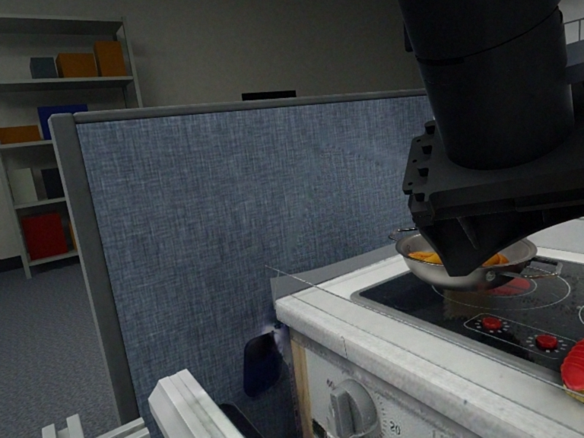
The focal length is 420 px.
farther of the oven knob @ (348, 417) and the spot at pixel (134, 344) = the spot at pixel (134, 344)
the oven knob @ (348, 417) distance from the spot at pixel (275, 238) = 0.221 m
depth reading for the spot at pixel (519, 299) = 0.328 m
estimated depth of the spot at pixel (296, 252) = 0.502 m
the spot at pixel (296, 252) / the spot at pixel (495, 109) distance = 0.353 m
the spot at pixel (275, 238) distance from lens = 0.484 m
direct distance the spot at pixel (142, 128)–the spot at pixel (519, 299) = 0.359 m
